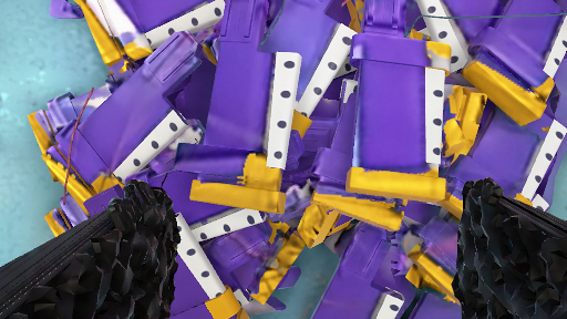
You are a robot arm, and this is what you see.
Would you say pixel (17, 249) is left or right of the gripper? left
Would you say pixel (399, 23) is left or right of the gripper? right
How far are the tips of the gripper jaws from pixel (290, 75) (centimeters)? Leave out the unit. 10.7
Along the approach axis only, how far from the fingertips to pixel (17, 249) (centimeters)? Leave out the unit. 11.2
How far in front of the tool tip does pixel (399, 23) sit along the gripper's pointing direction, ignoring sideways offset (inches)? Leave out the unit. 5.0
